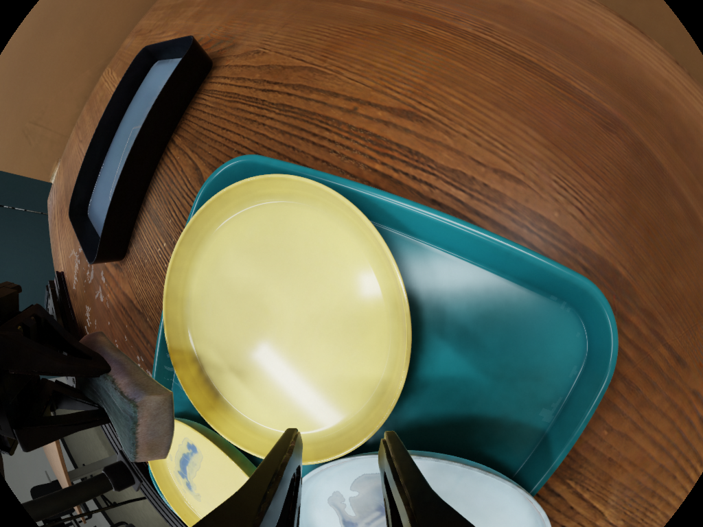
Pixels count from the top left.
Prompt: For this image, determine the depth of the black rimmed blue tray at <121, 148>.
Response: approx. 10.4 in

Prompt: What's the z-distance of the dark green sponge at <142, 413> from the camera?
Response: approx. 3.9 in

Prompt: The yellow plate at <255, 350> vs pixel <67, 272>: is the first one nearer the camera? (yes/no)
Response: yes

Prompt: depth of pixel <66, 138>
Response: approx. 17.0 in

